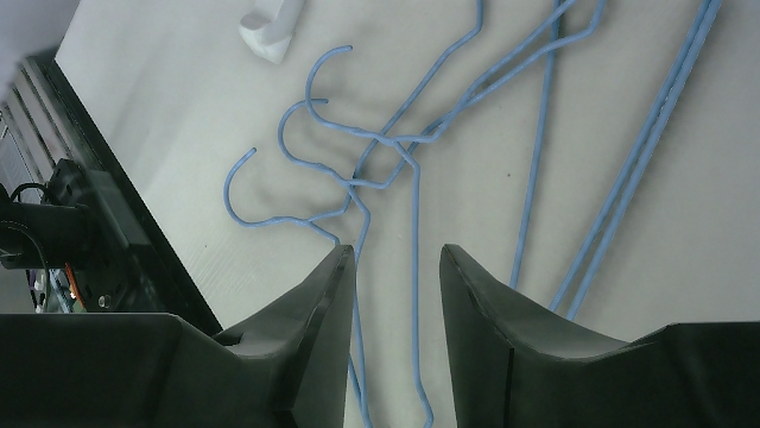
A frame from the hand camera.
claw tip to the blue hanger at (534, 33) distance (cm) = 17.5
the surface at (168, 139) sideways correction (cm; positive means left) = 20.1
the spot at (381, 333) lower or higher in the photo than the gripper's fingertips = lower
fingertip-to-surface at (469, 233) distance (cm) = 14.7
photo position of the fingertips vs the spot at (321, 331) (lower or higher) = higher
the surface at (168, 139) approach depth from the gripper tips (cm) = 25.0
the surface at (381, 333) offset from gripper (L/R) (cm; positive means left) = 0.4
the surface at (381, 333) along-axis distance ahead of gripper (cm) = 5.1
